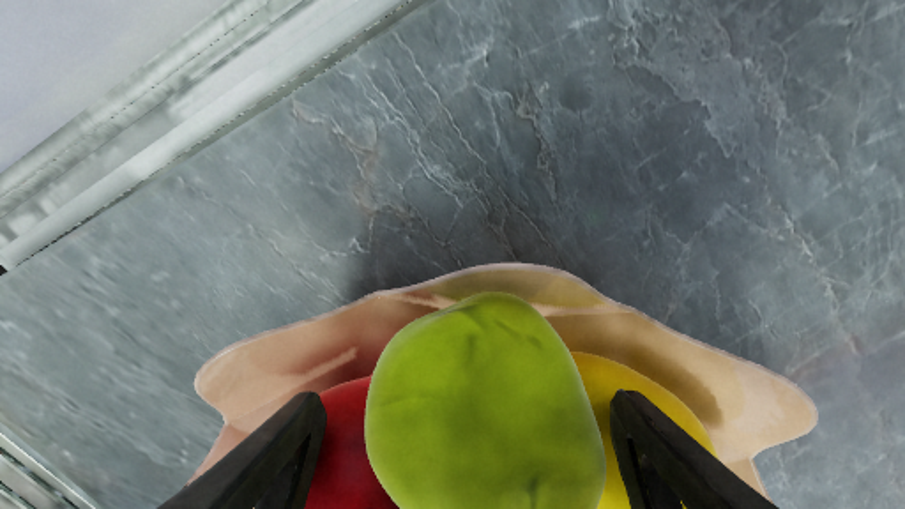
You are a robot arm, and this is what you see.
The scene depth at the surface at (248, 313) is 16.9 cm.
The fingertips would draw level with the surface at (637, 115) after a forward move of 8.5 cm.
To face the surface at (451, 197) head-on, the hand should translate 0.6 cm left and 4.1 cm up.
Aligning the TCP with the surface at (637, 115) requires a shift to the right.
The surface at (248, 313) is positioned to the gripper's left.
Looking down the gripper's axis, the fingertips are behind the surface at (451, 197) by 8.1 cm.
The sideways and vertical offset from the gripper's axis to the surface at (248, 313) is 11.6 cm left and 2.2 cm down.
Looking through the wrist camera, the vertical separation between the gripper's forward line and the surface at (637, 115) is 7.6 cm up.
